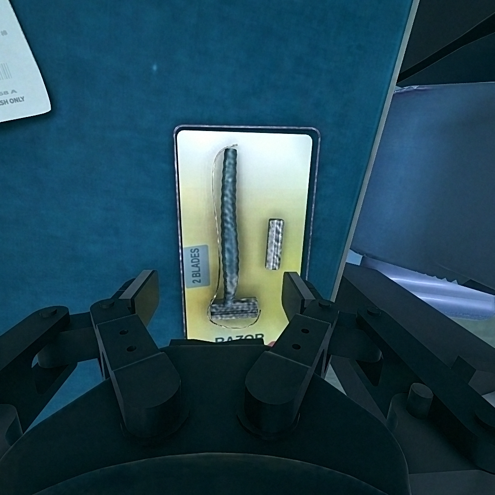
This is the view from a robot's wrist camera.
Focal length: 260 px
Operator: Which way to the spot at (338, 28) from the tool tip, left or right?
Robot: right
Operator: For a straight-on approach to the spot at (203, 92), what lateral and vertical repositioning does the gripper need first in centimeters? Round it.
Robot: 1 centimetre left, then 11 centimetres up
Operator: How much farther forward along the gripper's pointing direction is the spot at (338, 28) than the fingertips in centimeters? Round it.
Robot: about 5 centimetres
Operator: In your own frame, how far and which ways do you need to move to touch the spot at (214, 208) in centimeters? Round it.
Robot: 0 centimetres left, then 4 centimetres up, then 4 centimetres forward
